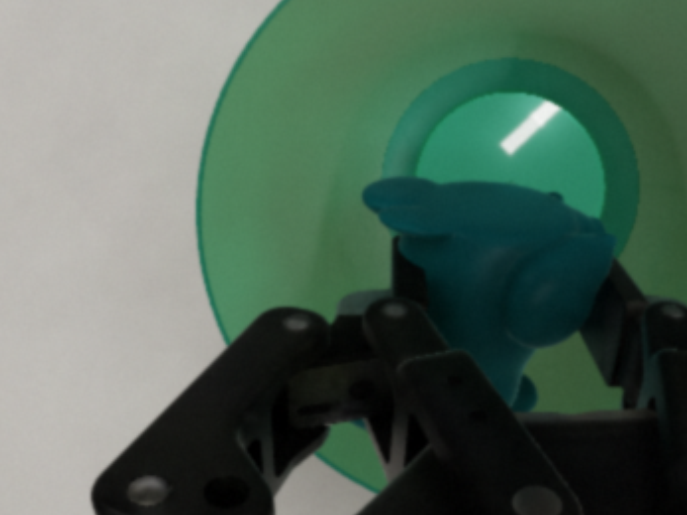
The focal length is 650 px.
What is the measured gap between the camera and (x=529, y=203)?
154mm

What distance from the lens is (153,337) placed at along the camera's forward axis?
0.271 metres

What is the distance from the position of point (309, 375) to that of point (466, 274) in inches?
1.72

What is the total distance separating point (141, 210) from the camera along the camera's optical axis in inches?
10.06

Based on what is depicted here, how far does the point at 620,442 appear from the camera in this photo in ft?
0.291

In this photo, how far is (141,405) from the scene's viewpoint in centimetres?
28.4

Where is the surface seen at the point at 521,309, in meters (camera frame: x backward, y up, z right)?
(-0.134, -0.011, 0.038)

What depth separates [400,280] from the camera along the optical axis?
13.9 centimetres

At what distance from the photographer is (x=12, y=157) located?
266 mm

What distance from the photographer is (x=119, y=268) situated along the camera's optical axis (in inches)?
10.48

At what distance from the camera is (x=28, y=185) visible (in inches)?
10.55

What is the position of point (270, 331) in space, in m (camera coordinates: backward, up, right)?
(-0.115, -0.013, -0.013)

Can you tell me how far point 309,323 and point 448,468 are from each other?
0.143ft

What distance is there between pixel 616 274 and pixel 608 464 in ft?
0.220

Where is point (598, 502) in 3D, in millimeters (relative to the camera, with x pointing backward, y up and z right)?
(-78, -33, 34)
